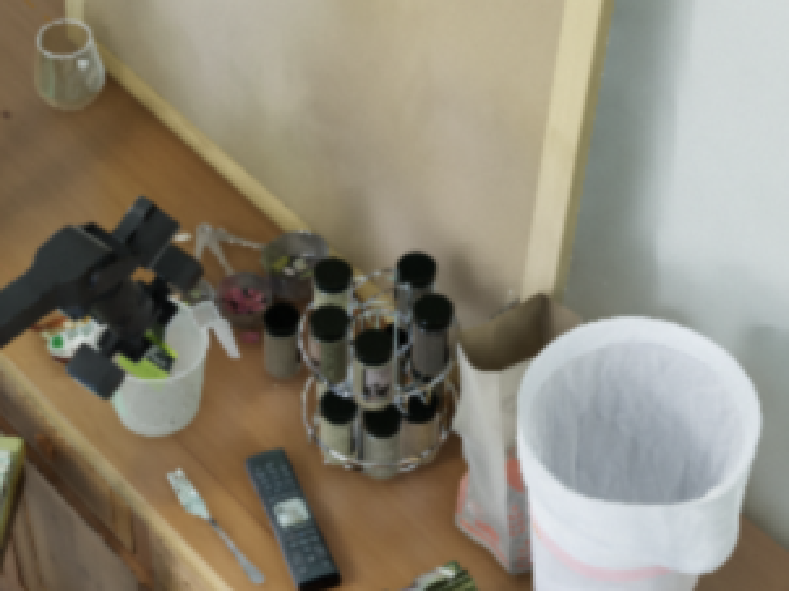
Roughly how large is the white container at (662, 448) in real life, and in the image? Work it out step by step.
Actual size ≈ 26.7 cm
Edge pixels: (638, 316), (638, 580)
Size in pixels = 580 - 316 = 264 px
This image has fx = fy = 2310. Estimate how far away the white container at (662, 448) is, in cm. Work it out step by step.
Distance from the camera = focal length · actual size / size in pixels = 2310 · 26.7 / 264 = 233.6 cm
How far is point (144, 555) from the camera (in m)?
2.89
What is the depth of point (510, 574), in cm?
253.6
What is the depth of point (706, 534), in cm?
221.1
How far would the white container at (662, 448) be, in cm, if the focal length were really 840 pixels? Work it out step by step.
Distance from the camera = focal length · actual size / size in pixels = 840 · 26.7 / 264 = 85.0 cm
